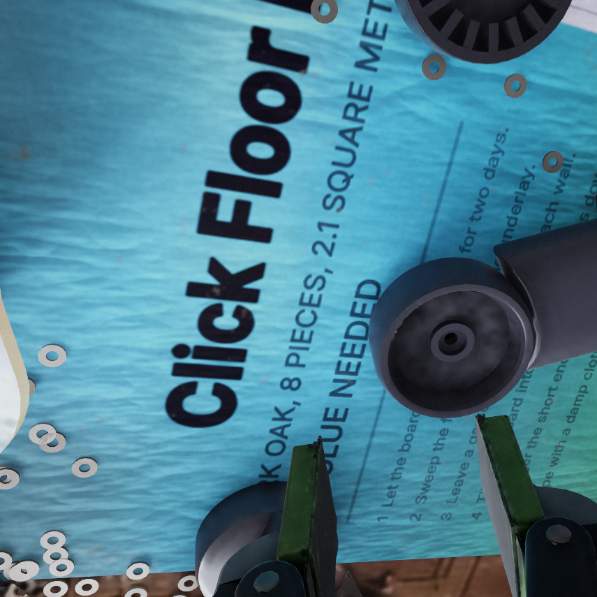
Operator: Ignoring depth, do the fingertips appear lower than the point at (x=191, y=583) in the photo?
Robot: No.
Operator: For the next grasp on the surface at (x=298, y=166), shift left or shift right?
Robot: Left.
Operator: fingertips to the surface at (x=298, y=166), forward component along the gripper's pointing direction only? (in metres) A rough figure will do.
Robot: 0.09 m.
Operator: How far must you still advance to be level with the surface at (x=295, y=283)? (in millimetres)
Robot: 97 mm.
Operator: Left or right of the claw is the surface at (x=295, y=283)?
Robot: Left.
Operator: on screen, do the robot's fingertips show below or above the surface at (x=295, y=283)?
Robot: Below.
